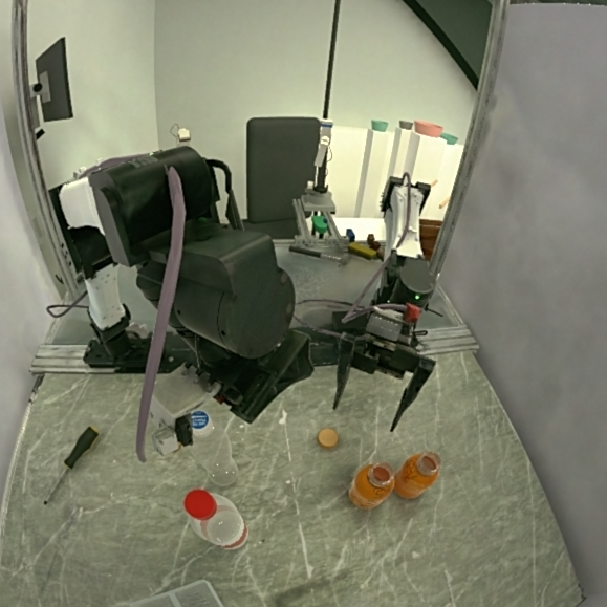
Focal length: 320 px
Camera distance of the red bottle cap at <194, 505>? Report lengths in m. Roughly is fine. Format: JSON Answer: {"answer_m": 0.27}
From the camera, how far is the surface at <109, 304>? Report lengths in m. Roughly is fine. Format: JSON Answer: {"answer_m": 0.48}
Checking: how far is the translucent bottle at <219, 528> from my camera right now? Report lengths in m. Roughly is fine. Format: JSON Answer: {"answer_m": 0.29}
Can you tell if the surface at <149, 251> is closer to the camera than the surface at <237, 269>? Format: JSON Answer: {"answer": false}
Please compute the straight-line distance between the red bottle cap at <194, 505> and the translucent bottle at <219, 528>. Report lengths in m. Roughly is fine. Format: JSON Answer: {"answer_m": 0.06}
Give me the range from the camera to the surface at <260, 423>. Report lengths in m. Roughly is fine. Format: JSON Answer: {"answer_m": 0.59}
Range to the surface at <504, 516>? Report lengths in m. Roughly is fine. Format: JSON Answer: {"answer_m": 0.43}
